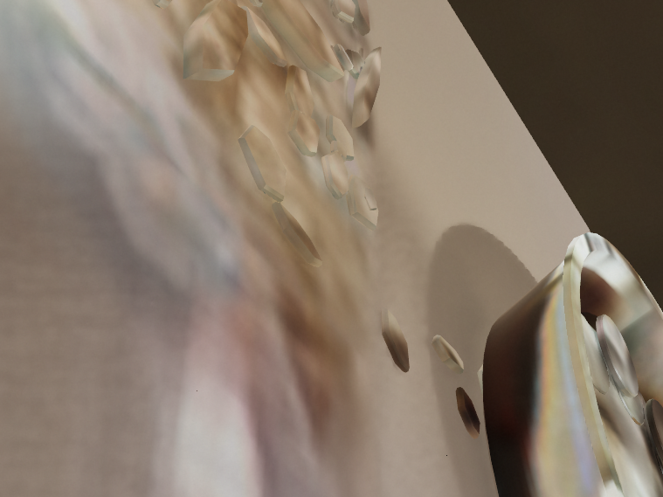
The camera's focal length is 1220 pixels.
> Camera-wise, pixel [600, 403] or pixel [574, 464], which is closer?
pixel [574, 464]
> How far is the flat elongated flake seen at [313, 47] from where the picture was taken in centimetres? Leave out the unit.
27.4
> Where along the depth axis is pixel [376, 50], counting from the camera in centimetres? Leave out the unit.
31.5
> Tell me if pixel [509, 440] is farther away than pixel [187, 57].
yes
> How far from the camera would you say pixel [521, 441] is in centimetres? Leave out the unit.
27.3
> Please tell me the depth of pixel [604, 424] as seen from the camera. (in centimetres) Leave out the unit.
31.6
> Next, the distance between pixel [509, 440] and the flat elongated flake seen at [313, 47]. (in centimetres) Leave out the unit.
9.9
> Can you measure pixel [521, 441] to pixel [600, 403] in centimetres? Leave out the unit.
5.5
